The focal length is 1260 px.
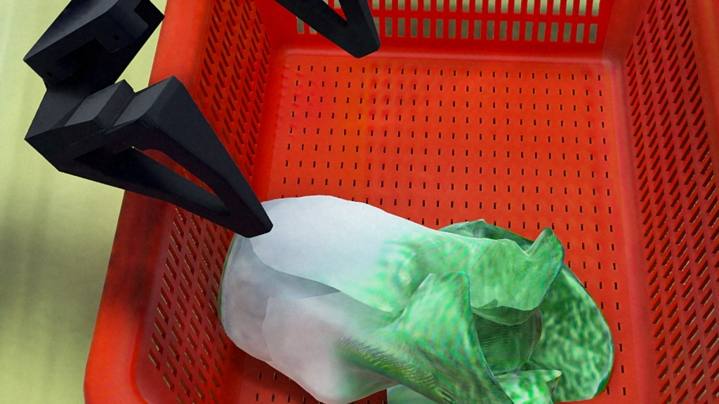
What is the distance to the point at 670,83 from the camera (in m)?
0.62

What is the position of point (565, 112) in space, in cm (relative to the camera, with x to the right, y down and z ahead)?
(11.3, -4.9, 69.2)

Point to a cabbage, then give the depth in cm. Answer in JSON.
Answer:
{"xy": [459, 333], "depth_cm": 48.1}

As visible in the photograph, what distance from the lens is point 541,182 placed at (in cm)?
66.1

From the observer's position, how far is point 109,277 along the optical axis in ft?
1.67

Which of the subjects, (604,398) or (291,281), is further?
(604,398)

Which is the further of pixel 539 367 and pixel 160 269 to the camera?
pixel 539 367

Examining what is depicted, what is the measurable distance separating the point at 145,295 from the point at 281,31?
0.26 m

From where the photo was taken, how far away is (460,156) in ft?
2.21

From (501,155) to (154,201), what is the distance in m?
0.22

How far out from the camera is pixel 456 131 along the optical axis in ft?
2.25

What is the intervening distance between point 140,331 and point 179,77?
13.7 centimetres

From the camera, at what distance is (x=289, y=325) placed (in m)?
0.55

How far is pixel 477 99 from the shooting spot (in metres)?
0.70

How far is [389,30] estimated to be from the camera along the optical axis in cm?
74.2

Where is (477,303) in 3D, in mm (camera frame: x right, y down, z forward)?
(49, 42, 526)

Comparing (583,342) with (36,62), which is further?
(583,342)

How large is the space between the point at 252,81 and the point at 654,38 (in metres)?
0.21
